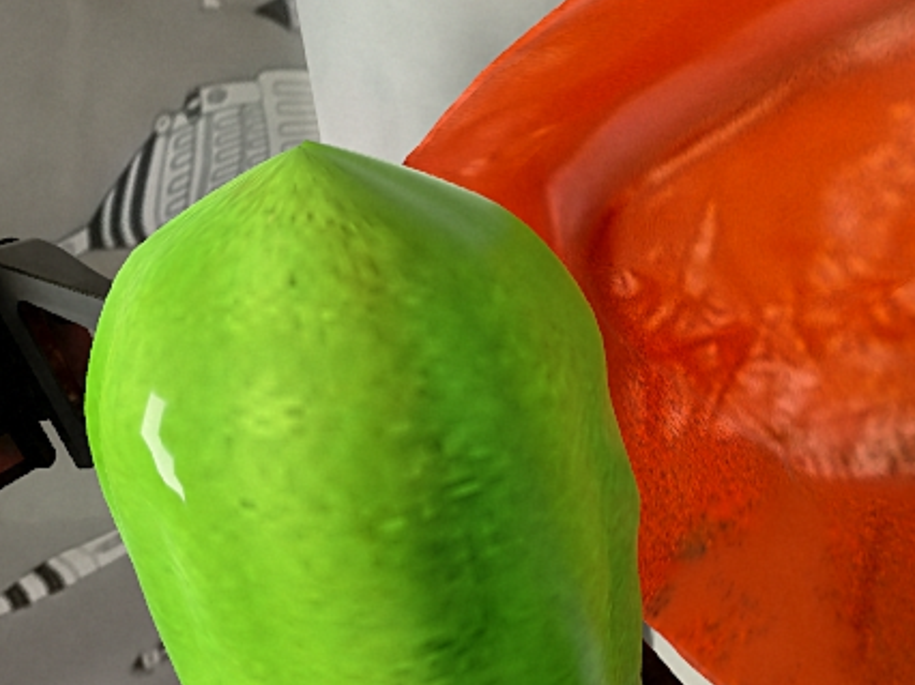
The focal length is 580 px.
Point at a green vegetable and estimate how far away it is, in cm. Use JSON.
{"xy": [381, 353], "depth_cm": 3.6}
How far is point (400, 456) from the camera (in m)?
0.04
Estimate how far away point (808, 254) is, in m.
0.19
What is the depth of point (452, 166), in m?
0.20
